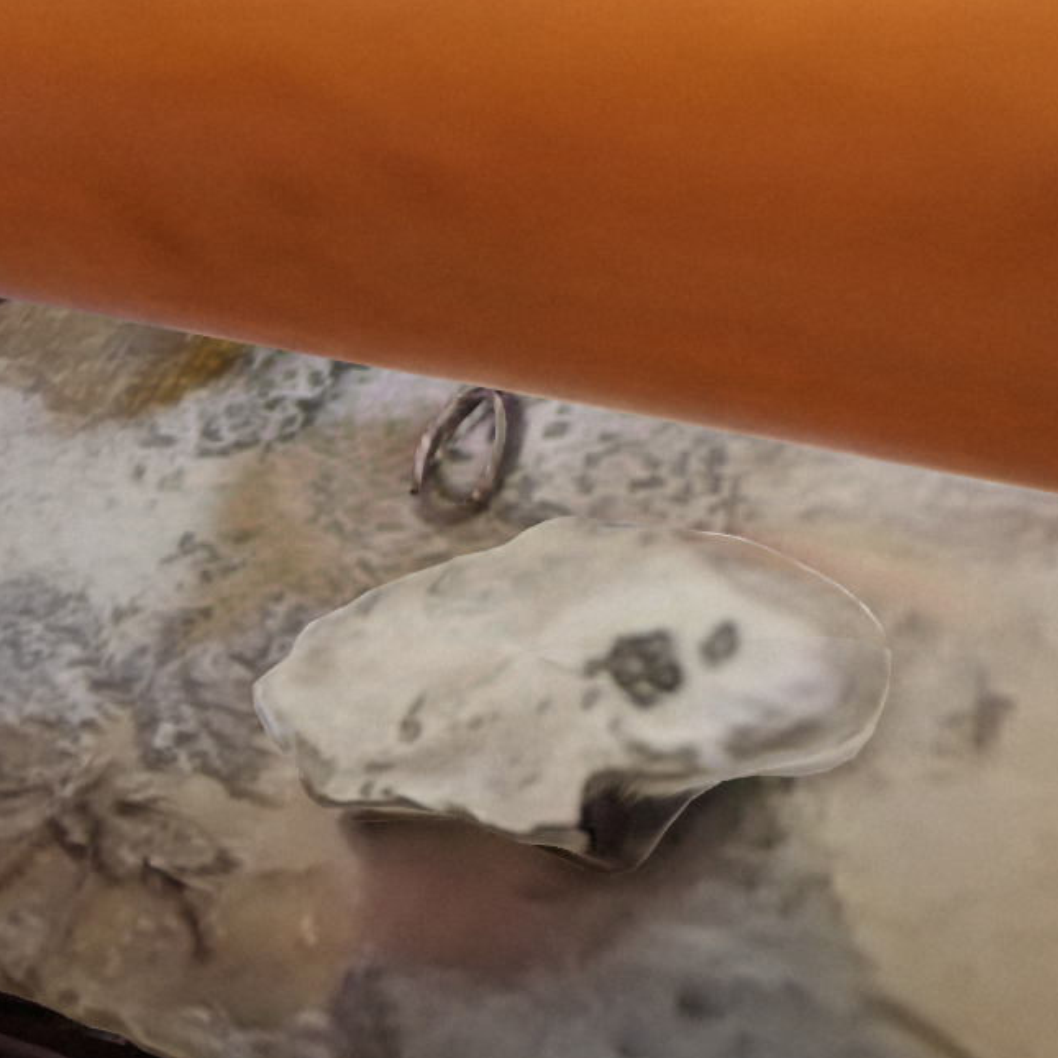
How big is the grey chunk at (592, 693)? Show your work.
True size ≈ 19.8 cm
Edge pixels: (315, 802), (851, 593)
Size in pixels = √((851 − 315)² + (802 − 593)²) = 575 px
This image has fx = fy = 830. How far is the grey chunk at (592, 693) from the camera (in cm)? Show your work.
Depth = focal length × true size ÷ size in pixels = 830 × 19.8 ÷ 575 = 28.6 cm
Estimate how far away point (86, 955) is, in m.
0.359
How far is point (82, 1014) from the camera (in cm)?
34.8
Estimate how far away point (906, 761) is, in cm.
31.4
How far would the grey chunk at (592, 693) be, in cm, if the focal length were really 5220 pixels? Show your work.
Depth = focal length × true size ÷ size in pixels = 5220 × 19.8 ÷ 575 = 179.7 cm
